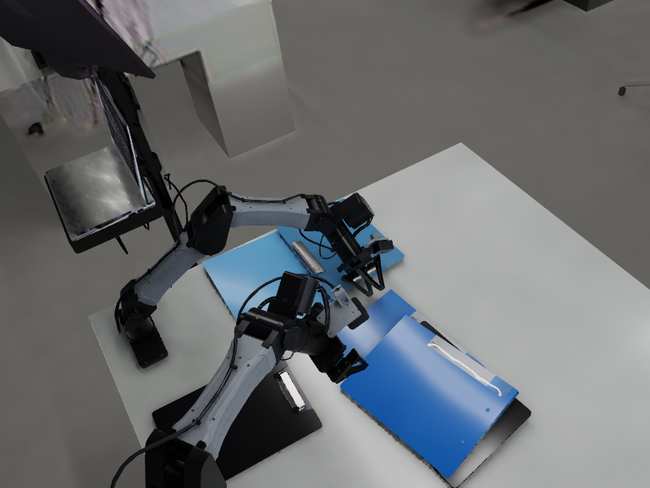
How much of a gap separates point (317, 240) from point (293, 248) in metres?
0.071

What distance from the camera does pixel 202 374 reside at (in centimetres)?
143.9

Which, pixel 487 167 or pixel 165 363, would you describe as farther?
pixel 487 167

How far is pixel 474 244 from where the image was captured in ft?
5.291

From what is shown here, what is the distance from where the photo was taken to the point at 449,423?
1.247 metres

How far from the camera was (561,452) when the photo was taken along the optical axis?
3.987ft

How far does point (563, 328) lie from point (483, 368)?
0.249 m

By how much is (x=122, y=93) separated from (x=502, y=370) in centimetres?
117.8

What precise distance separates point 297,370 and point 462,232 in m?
0.586

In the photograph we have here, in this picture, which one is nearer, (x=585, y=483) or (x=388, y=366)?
(x=585, y=483)

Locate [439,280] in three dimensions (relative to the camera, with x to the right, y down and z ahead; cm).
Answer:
(28.9, 9.1, 154.6)

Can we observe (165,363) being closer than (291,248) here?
Yes

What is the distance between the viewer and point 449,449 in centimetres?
121.9

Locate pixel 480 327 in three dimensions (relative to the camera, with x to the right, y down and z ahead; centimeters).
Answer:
(36.5, 19.6, 143.6)

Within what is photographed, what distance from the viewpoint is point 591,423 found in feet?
4.098

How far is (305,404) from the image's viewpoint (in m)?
1.351

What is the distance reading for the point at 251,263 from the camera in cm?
164.5
